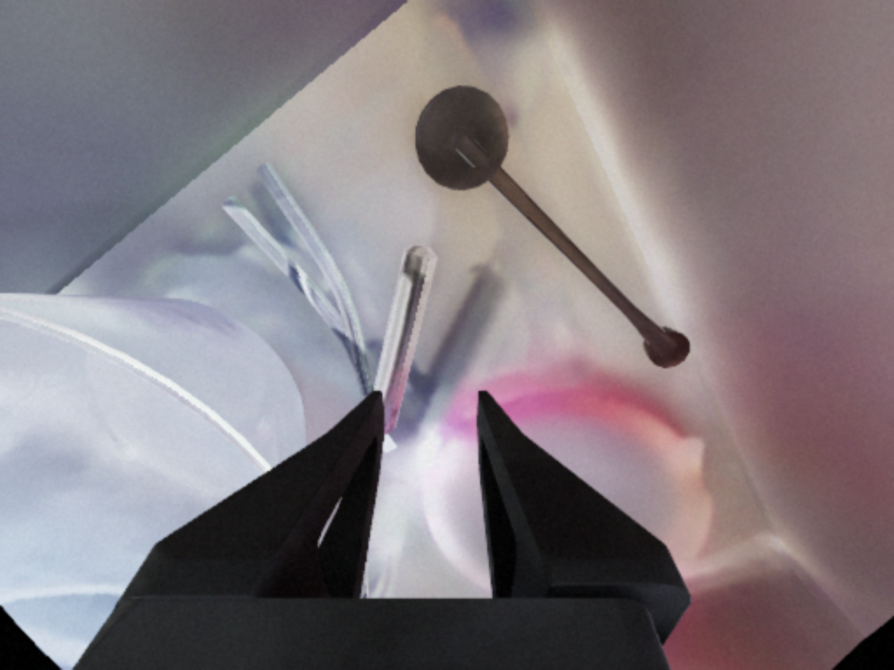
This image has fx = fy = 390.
The three-part move needed to put the fingertips on the dark brown spoon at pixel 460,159 is 0.013 m to the right, 0.059 m up and 0.131 m forward.
The distance separating the metal whisk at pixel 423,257 from the fingertips is 0.110 m.
Depth aside, aligning with point 475,475 needs a move of 0.027 m to the right and 0.156 m down.
Taken left-right from the claw, point 259,18 is located 0.066 m to the left.
Distance from the fingertips to point 323,403: 0.176 m.
The remaining forward travel before the fingers are even with point 475,475 is 0.096 m.
The fingertips would come level with point 259,18 after a forward move of 0.092 m.
